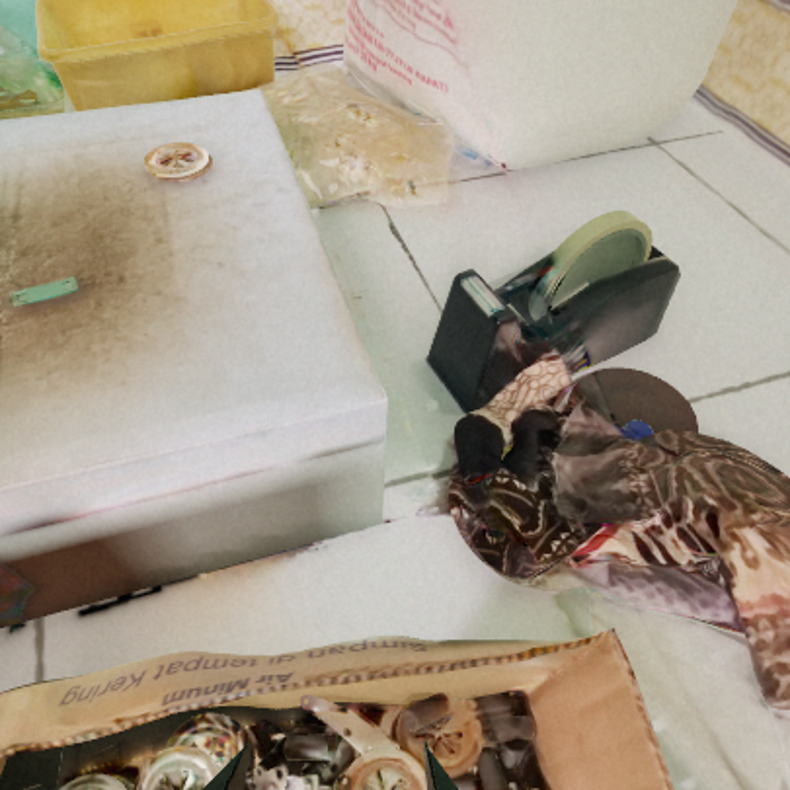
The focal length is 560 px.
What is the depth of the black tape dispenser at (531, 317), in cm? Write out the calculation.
Physical span ≈ 17.1 cm
Edges: (427, 356), (676, 264)
Span in the image = √((676 − 427)² + (356 − 264)²) = 265 px
Distance from the camera = focal length × physical span / span in the image = 560 × 17.1 / 265 = 36.1 cm
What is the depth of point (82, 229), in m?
0.30
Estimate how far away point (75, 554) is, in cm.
26.0
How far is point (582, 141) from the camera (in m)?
0.53
